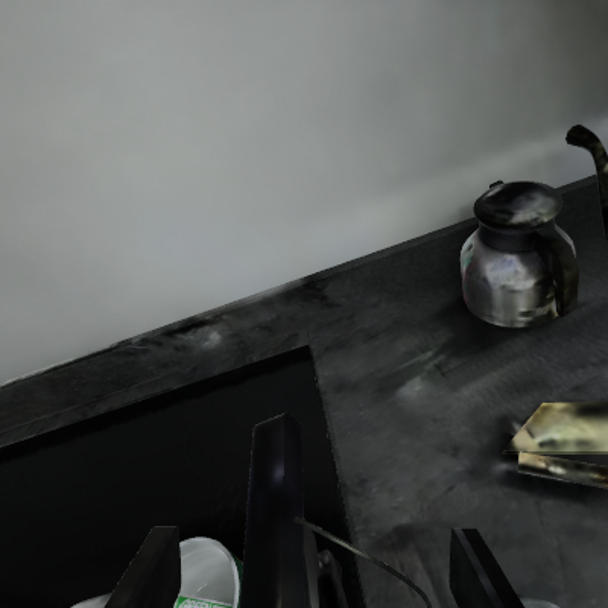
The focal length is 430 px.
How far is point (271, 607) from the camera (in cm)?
27.5
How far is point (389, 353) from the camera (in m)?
0.712
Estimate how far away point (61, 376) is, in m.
0.786
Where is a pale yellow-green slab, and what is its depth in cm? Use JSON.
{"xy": [552, 418], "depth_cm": 54.7}
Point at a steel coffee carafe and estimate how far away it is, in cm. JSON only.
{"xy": [500, 275], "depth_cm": 62.3}
